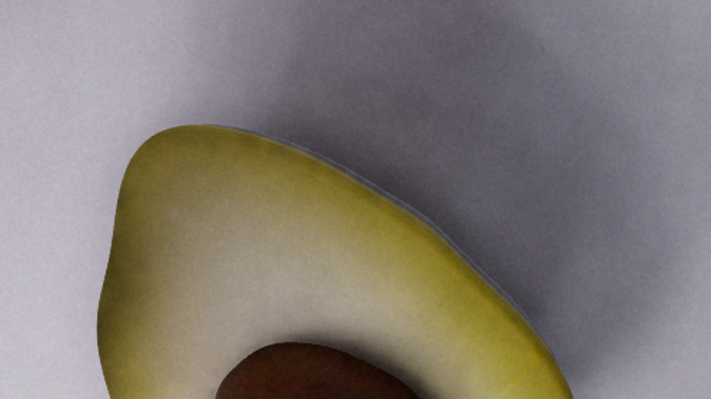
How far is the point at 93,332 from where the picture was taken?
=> about 17.2 centimeters
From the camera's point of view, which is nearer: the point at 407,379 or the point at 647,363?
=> the point at 407,379
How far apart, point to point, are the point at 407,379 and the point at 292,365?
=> about 1.5 centimeters
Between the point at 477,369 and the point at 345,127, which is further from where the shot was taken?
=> the point at 345,127
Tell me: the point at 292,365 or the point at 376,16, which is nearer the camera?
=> the point at 292,365
